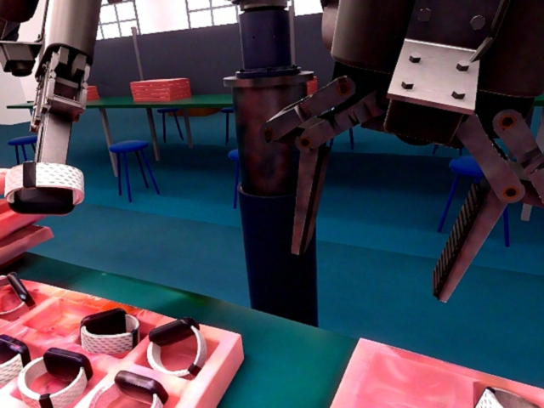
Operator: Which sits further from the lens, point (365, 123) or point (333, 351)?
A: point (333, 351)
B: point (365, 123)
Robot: A
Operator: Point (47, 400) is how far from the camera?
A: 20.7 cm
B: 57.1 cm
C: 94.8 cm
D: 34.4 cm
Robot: D
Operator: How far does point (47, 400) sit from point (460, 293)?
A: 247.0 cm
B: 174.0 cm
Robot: B
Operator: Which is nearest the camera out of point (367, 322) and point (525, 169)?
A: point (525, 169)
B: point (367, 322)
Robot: A
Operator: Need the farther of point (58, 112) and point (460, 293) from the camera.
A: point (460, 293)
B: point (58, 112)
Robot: A
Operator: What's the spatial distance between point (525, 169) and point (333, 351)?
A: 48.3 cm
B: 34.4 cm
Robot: B
